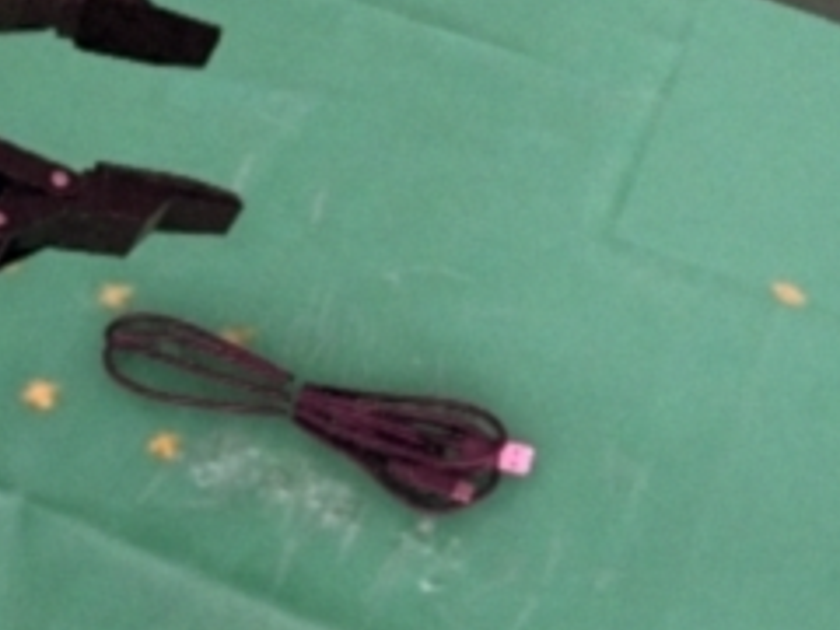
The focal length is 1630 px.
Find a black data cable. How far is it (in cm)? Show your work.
Pixel: (439, 474)
Edges: (315, 439), (528, 469)
Size in pixels = √((528 − 315)² + (469 − 439)²) = 215 px
Physical size ≈ 9.0 cm
Depth = focal length × physical size ÷ size in pixels = 1630 × 9.0 ÷ 215 = 68.2 cm
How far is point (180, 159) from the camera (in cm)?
77.5
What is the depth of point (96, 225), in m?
0.429
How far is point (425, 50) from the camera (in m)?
0.843
